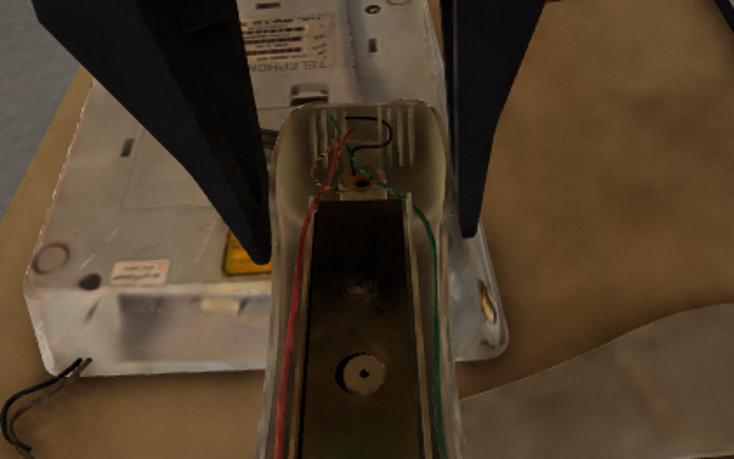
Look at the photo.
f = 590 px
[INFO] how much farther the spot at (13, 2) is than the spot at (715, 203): 94.4 cm
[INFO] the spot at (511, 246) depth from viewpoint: 25.3 cm
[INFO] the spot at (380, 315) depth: 12.9 cm
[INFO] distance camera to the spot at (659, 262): 24.5 cm
